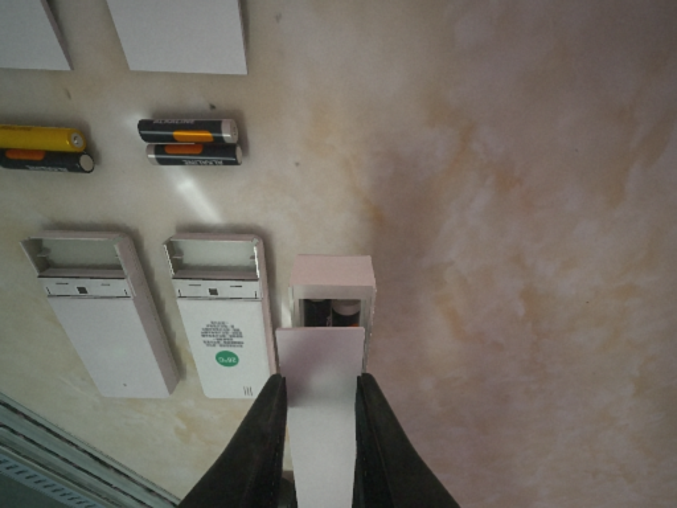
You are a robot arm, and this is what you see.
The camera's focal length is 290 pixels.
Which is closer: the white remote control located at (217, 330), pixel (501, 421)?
That would be the white remote control located at (217, 330).
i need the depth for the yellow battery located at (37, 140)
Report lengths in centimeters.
13 cm, roughly.
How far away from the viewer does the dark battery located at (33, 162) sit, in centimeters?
Somewhere near 14 cm.
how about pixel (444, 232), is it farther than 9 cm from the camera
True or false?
true
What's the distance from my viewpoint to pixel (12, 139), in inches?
I'd say 5 in.
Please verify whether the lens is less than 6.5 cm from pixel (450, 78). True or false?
false
